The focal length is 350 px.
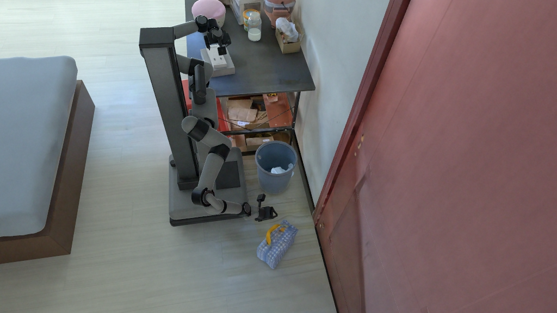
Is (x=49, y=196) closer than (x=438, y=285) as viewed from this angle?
No

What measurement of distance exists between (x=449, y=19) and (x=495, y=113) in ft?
0.880

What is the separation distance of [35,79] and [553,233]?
257.8 cm

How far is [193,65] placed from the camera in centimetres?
161.2

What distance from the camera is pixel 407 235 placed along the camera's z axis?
45.18 inches

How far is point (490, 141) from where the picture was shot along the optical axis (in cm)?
75.4

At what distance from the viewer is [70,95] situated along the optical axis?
2233mm

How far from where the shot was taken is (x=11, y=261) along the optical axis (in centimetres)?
195.0

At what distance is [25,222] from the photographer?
1.636 meters

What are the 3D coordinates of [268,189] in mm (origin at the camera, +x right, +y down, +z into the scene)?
(-63, 219, 2304)

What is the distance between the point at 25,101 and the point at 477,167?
231.5cm

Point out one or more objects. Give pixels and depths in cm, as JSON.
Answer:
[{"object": "white cloth", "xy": [284, 30], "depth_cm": 209.7}, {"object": "cardboard box", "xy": [286, 50], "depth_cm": 210.4}]

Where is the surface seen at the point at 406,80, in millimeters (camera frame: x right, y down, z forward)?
(390, -233, 1057)

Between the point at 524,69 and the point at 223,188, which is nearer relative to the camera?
the point at 524,69

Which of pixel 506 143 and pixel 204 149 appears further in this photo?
pixel 204 149

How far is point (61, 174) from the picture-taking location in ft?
6.606

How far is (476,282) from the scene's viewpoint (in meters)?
0.845

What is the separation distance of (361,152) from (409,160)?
14.43 inches
